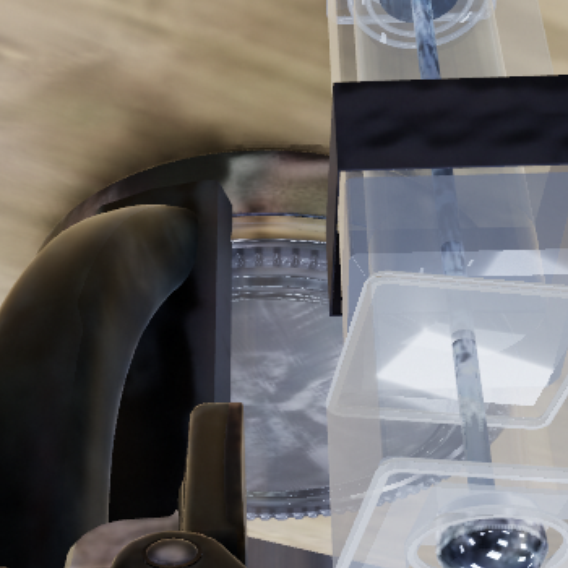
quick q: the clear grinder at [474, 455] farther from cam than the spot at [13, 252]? Nope
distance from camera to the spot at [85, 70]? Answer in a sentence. The range from the camera to the spot at [85, 70] is 31.7 centimeters.
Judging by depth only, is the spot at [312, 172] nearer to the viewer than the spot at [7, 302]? Nope
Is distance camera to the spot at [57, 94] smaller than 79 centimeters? Yep
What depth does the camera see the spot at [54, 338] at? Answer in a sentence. The distance between the lens and the spot at [54, 338] is 22.8 centimeters.
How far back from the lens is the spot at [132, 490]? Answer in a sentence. The camera sees the spot at [132, 490] at a depth of 26.8 centimeters.
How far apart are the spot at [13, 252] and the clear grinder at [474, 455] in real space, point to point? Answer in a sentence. The distance of the spot at [13, 252] from the clear grinder at [474, 455] is about 23.1 centimeters.
